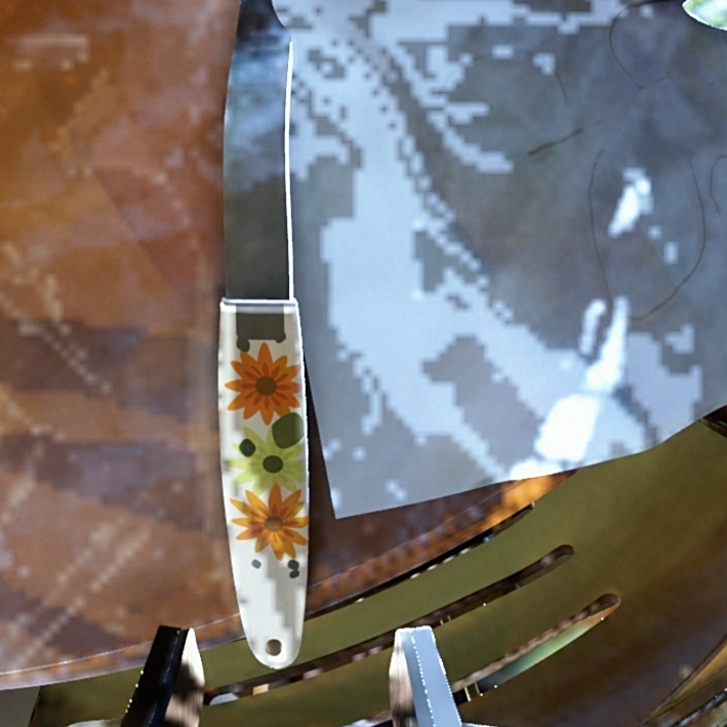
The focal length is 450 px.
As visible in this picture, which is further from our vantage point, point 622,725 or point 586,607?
point 586,607

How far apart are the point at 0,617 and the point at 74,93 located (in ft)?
0.645

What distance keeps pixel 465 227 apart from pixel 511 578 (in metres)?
0.183

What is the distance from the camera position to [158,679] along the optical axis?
0.195ft

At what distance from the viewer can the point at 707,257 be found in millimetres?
122

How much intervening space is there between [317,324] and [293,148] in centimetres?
4.4

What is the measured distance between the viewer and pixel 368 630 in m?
0.209

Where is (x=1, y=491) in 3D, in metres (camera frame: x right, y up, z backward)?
(-0.117, -0.044, -0.110)

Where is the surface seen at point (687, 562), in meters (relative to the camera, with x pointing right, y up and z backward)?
(0.153, -0.092, -0.161)

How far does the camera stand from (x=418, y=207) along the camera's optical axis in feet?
0.335

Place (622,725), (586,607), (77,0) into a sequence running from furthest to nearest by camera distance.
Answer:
(586,607) > (622,725) > (77,0)

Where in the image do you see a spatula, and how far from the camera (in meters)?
[263, 541], 0.114 meters

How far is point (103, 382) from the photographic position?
0.108 meters

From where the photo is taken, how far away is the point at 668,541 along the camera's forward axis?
0.174 metres

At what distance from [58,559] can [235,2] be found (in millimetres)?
181

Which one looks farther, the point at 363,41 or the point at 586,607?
the point at 586,607

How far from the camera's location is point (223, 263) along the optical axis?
0.347ft

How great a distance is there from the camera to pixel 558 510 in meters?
0.221
